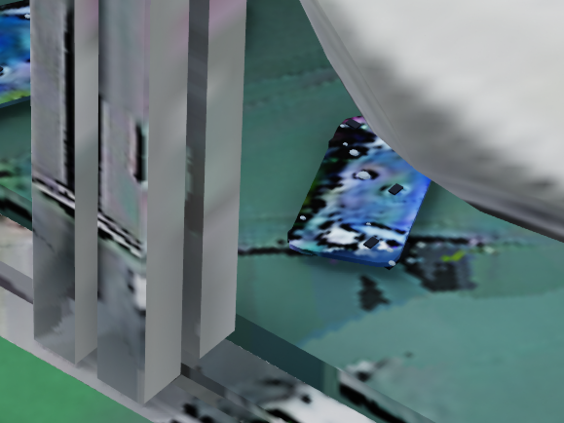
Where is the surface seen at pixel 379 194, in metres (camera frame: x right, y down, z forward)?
(0.028, -0.005, 1.143)

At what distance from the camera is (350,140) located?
1161 mm

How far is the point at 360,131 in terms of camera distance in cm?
116.4

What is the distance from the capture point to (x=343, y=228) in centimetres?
113.2

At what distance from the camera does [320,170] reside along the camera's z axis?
1151mm

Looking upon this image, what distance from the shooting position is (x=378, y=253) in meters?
1.12

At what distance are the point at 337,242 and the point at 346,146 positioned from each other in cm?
4.1

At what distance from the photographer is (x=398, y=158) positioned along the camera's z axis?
3.790 ft

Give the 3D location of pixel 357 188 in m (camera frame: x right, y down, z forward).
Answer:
(0.022, -0.006, 1.145)

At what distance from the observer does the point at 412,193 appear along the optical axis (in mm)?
1144

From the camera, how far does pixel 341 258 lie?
1.12 m

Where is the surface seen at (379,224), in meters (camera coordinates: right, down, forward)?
(0.027, 0.004, 1.134)

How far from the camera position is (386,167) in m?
1.15
